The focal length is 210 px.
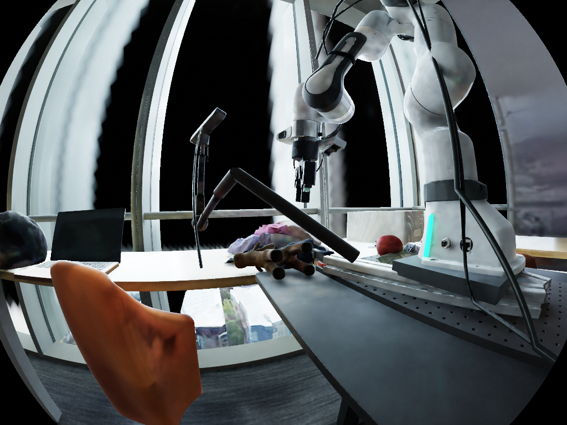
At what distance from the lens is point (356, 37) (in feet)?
1.256

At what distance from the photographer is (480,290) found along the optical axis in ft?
0.561

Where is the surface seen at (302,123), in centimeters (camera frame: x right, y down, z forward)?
(5.1, -23.7, 53.1)

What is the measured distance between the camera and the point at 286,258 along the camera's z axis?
535mm

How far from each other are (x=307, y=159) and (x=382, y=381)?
1.641ft

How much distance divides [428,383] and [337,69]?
0.560 meters

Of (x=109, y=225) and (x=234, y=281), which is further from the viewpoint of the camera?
(x=109, y=225)

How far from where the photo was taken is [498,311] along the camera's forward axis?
168mm

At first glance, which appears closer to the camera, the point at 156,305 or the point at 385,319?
the point at 385,319

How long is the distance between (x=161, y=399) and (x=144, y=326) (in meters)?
0.199

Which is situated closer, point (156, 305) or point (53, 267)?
point (53, 267)

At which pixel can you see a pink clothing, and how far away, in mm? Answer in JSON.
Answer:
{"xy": [272, 227], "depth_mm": 772}

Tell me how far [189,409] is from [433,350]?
1.088m

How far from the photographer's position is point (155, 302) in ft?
3.086

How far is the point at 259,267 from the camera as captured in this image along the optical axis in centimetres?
59.8

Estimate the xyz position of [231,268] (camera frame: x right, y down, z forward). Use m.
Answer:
(-0.159, 0.171, 0.631)

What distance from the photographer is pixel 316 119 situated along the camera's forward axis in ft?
1.755

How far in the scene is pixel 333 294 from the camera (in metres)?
0.380
